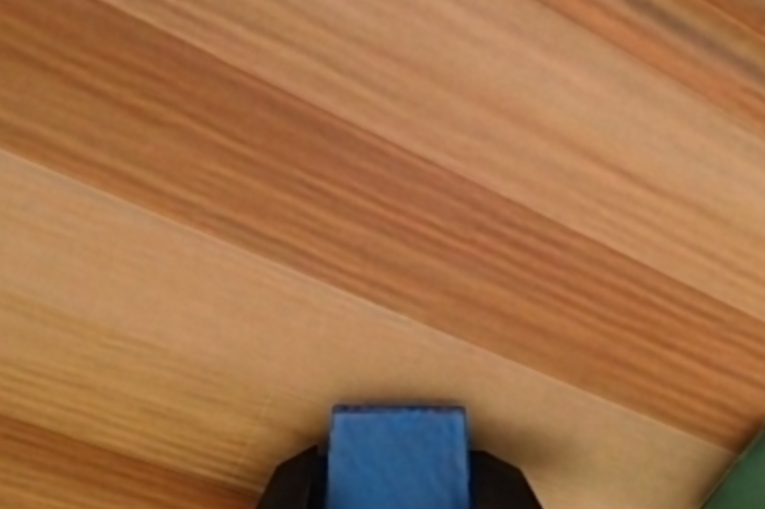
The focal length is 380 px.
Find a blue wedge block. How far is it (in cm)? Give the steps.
Position in the image: (373, 504)
Endpoints: (326, 485), (469, 487)
Span in pixels = √((469 - 326)² + (487 - 485)²) = 143 px
Real span ≈ 2.9 cm
Depth = focal length · real span / span in pixels = 380 · 2.9 / 143 = 7.7 cm
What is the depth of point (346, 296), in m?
0.078
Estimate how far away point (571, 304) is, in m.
0.079
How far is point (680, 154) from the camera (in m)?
0.070
